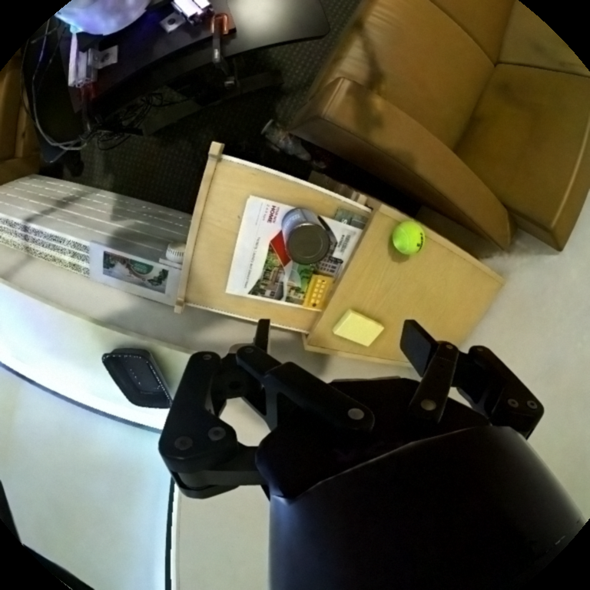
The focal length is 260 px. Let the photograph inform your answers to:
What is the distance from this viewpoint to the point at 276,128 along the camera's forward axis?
94.4cm

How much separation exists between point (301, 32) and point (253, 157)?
776 millimetres

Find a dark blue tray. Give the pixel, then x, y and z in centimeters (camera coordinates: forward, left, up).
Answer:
(124, 367), at (55.5, 45.2, -19.3)

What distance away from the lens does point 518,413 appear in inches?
2.43

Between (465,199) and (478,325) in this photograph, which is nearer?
(465,199)

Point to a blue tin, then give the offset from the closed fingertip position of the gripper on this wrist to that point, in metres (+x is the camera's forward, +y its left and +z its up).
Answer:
(309, 246), offset (0.239, 0.005, 0.098)

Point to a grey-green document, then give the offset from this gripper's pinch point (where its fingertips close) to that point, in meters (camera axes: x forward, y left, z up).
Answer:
(346, 218), offset (0.329, -0.077, 0.177)

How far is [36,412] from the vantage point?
1.484 feet

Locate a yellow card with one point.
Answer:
(316, 284)

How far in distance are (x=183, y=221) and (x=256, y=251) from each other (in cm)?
51.9

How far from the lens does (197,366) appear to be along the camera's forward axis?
9.6 cm

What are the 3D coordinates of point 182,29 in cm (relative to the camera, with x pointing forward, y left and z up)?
(21.6, 17.9, 42.2)

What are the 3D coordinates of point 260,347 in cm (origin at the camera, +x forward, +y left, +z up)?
(11.9, 1.6, -2.5)

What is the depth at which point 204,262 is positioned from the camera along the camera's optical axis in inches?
20.43

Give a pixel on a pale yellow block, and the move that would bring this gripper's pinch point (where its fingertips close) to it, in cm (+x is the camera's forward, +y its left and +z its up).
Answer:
[360,326], offset (42.2, -12.9, -5.5)

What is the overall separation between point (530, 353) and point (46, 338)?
137.0cm

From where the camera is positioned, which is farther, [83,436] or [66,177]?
[66,177]

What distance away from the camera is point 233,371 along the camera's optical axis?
4.10 inches

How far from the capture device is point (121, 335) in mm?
498

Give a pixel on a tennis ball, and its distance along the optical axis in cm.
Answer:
(408, 235), 43.7 cm

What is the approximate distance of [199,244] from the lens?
49.6 centimetres

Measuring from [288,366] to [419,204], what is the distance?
129.6cm
